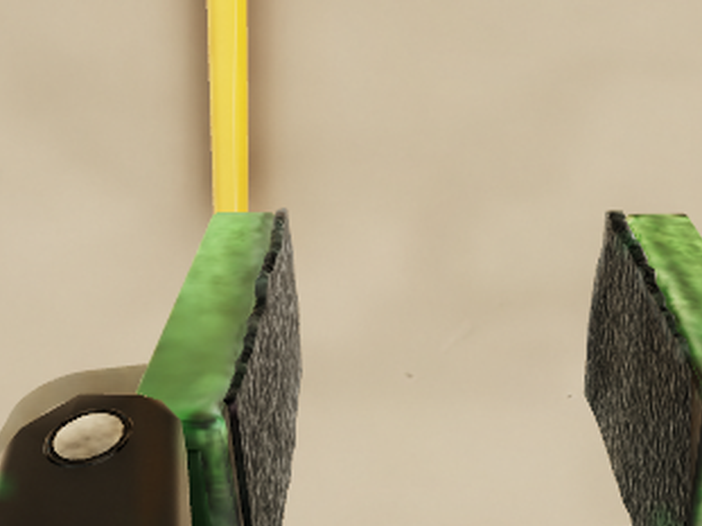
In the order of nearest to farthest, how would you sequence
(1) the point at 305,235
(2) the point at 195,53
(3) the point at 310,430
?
(2) the point at 195,53 → (1) the point at 305,235 → (3) the point at 310,430

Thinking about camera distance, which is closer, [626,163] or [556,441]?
[626,163]

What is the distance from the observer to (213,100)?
16.5 centimetres

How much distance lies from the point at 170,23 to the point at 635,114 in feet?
0.319

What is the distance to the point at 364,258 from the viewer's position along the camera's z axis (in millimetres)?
196

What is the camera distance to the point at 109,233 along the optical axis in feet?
0.631

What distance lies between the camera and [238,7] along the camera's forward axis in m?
0.153

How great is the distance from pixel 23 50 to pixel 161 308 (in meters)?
0.068

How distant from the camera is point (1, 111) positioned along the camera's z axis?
0.174m

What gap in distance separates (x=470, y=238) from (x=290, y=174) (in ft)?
0.146

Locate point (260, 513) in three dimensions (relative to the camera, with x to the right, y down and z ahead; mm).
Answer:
(-8, 22, 74)

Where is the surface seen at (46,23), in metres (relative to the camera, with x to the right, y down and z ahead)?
(-0.059, -0.046, 0.163)

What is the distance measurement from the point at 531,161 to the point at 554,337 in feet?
0.174

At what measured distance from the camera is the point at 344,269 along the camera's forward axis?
198mm

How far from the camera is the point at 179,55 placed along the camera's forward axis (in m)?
0.166

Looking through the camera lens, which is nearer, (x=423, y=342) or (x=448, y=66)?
(x=448, y=66)

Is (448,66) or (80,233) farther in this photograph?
(80,233)

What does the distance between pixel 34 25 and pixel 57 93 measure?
0.014 meters

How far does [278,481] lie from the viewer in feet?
0.272

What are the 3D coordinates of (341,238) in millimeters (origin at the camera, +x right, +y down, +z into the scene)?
(-2, -6, 192)

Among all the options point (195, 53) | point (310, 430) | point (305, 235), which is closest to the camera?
point (195, 53)

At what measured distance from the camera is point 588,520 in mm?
256
